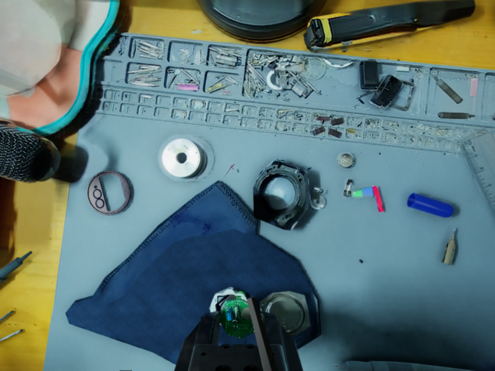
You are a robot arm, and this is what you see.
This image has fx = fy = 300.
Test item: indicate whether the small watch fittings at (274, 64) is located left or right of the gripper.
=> Right
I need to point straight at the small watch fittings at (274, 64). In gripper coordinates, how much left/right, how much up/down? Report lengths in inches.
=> Right: 1.0 in and up: 6.8 in
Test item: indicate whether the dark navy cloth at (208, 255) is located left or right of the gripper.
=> Left
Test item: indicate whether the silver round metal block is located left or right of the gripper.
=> Left
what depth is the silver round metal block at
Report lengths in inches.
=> About 8.8 in
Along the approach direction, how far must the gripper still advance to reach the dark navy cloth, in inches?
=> About 1.1 in
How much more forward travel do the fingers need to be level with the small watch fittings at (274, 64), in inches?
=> About 1.7 in
